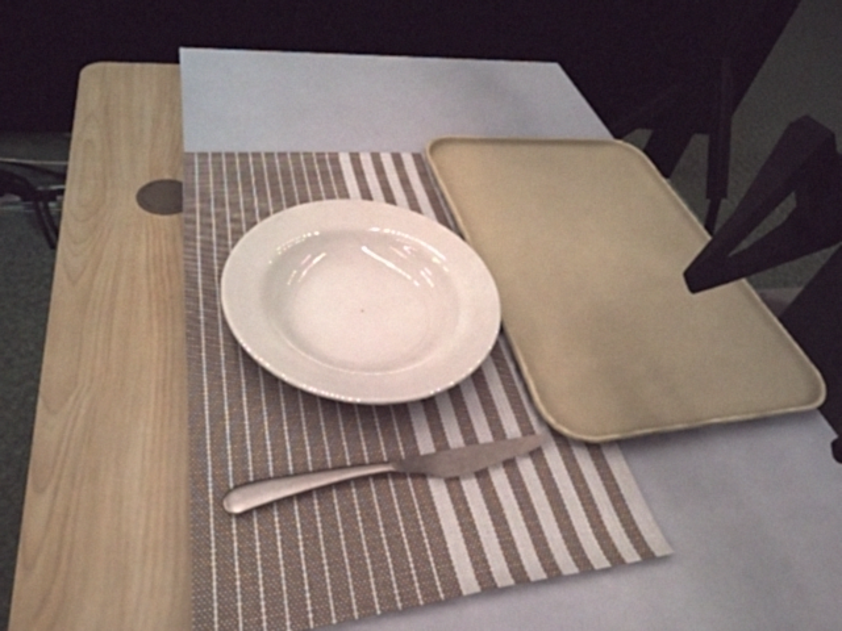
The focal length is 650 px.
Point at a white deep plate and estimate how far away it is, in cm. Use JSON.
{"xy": [421, 292], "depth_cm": 53.7}
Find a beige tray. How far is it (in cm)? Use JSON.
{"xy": [597, 274], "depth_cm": 60.5}
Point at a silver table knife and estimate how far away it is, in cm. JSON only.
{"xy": [315, 479], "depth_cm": 41.4}
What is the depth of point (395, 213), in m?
0.559
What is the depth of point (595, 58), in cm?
200.5
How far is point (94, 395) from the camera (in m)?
0.462
